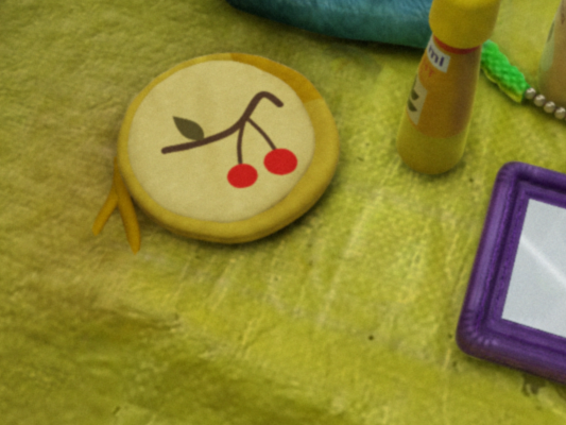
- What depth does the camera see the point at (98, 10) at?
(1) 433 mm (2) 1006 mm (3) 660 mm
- (1) 433 mm
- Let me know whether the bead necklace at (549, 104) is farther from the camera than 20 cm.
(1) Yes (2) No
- (1) Yes
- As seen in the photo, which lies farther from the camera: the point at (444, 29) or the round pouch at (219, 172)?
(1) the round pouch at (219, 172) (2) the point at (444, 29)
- (1) the round pouch at (219, 172)
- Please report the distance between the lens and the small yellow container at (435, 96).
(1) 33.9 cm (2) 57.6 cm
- (1) 33.9 cm
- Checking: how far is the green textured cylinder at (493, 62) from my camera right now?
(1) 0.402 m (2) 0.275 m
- (1) 0.402 m
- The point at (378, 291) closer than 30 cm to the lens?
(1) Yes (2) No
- (2) No
